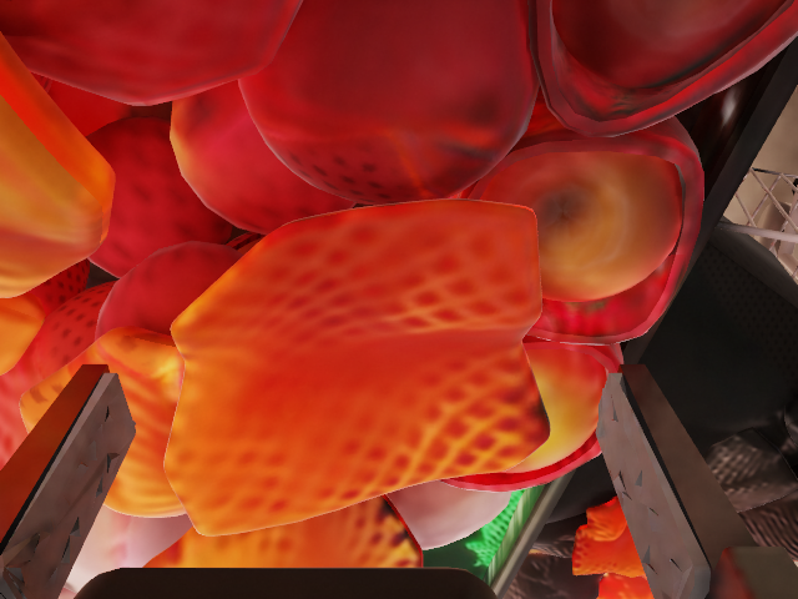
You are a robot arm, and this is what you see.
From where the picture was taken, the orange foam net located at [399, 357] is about 0.168 m away.
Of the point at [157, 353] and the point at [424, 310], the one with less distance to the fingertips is the point at [424, 310].
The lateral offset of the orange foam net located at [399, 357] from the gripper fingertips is 0.006 m to the right.
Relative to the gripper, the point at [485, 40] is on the right.
